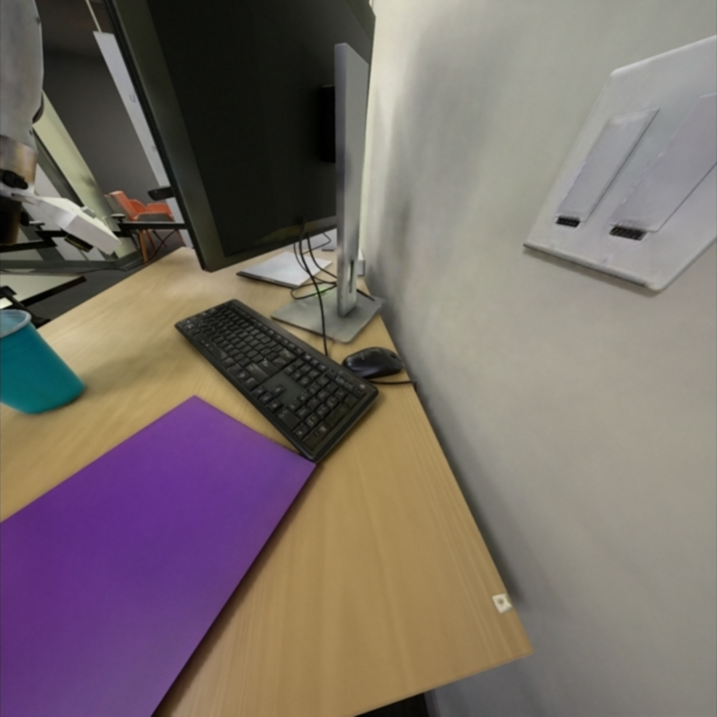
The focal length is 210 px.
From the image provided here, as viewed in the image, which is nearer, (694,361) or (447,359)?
(694,361)

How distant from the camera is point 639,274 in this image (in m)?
0.139

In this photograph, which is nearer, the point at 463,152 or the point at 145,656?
the point at 145,656

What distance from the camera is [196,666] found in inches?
5.94

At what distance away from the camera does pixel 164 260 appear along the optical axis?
30.29 inches

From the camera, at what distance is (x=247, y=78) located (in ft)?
0.698

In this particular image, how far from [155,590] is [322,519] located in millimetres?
137

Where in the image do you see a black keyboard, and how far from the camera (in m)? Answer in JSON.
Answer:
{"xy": [302, 378], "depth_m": 0.332}

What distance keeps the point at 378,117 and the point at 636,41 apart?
2.675 ft

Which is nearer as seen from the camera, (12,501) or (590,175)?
(590,175)

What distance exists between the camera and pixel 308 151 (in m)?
0.320

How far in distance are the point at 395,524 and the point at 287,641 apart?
119mm

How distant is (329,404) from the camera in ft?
0.979

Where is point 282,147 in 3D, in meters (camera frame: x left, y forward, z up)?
(0.100, 0.272, 0.275)

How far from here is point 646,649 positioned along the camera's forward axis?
15.1 centimetres

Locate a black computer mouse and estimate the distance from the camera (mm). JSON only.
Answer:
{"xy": [359, 363], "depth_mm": 357}

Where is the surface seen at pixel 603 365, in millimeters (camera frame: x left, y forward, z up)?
(-194, 165, -6)

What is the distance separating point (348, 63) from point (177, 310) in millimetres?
565

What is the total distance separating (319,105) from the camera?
1.015 ft
